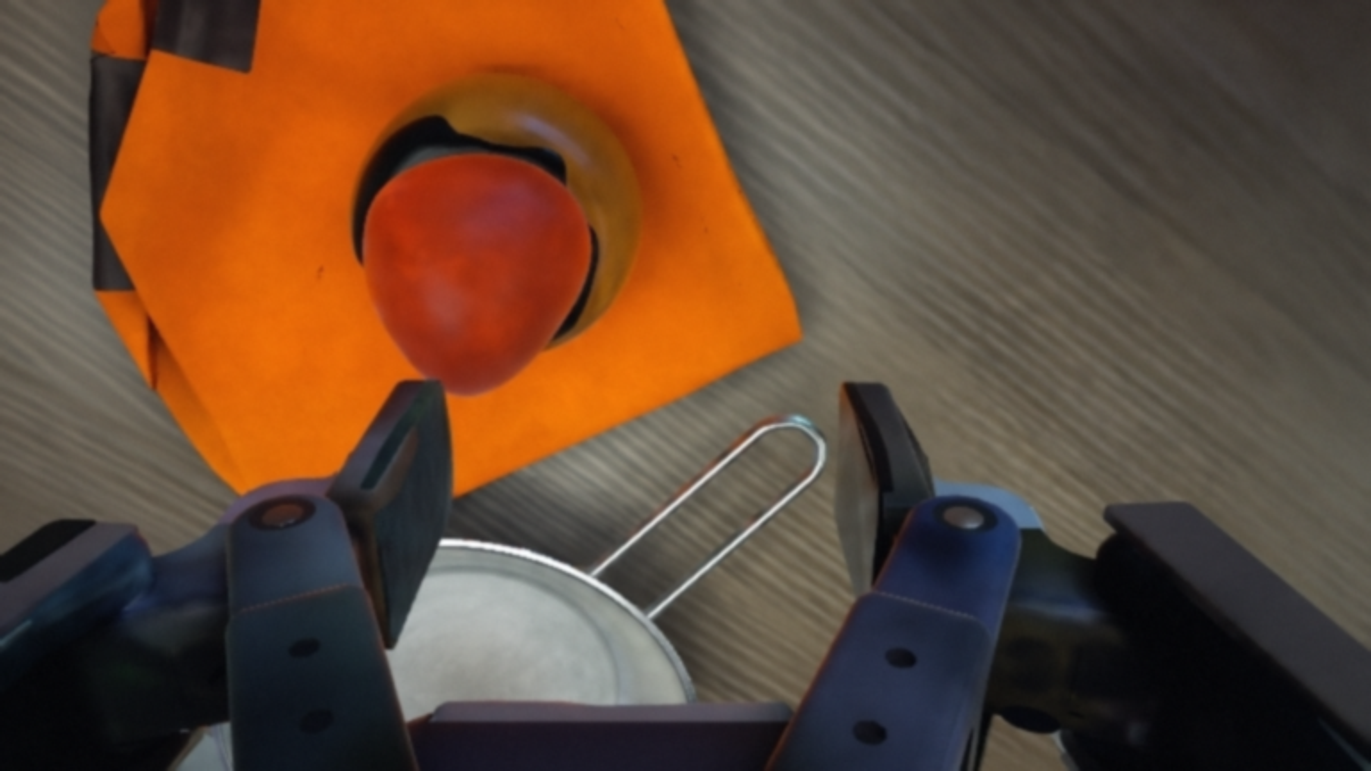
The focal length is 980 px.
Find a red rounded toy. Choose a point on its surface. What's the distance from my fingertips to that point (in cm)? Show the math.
Where the fingertips would meet: at (644, 426), depth ~ 15.6 cm
Red rounded toy: at (445, 282), depth ~ 16.5 cm
Forward = object depth - fingertip depth = 16.5 - 15.6 = 0.9 cm
Right of the fingertips ~ -3.4 cm
Down from the fingertips ~ -2.4 cm
Straight-line distance = sqrt(forward**2 + right**2 + down**2) = sqrt(0.9**2 + (-3.4)**2 + (-2.4)**2) = 4.3 cm
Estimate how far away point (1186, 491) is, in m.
0.276
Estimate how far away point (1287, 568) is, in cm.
28.8
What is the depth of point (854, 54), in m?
0.224
